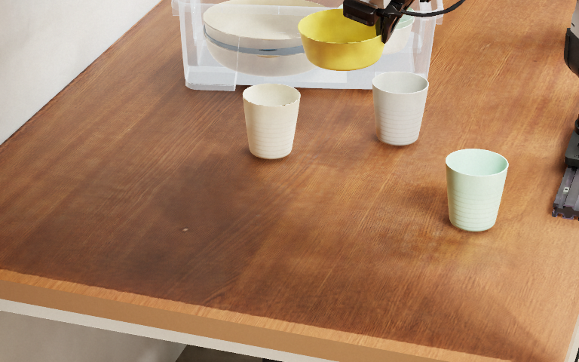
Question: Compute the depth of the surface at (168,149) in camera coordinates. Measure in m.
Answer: 2.24 m

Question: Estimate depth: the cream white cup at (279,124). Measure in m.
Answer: 2.19 m

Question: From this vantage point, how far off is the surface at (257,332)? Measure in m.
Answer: 1.85 m

